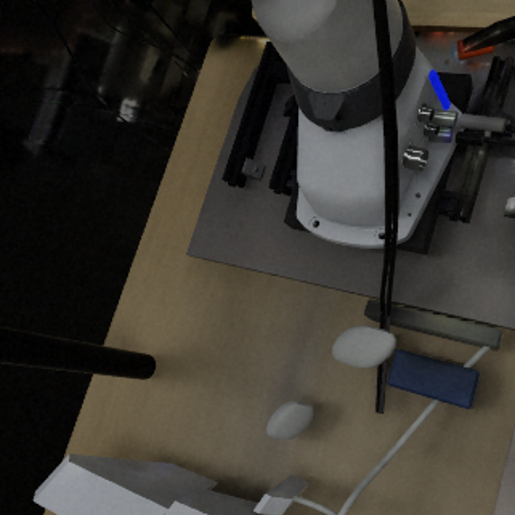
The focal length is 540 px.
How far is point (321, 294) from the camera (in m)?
0.66
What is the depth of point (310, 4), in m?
0.39
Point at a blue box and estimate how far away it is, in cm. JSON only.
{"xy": [448, 377], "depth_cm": 54.0}
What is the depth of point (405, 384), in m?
0.55
